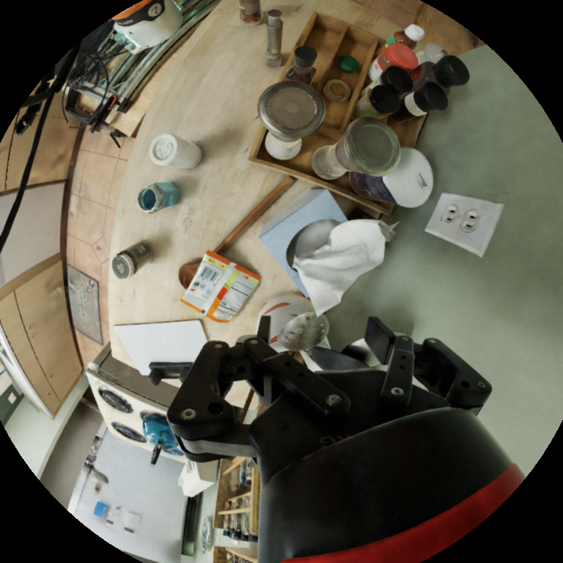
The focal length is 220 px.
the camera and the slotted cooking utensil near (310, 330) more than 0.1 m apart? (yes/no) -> Yes.
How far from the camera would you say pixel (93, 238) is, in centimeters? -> 124.2 cm.
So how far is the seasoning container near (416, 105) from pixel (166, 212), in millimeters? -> 493 mm.
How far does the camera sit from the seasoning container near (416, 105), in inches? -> 8.4 in.
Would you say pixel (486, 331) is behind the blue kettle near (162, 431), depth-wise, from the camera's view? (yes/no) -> No.
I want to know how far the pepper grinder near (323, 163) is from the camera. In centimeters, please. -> 29.4 cm.
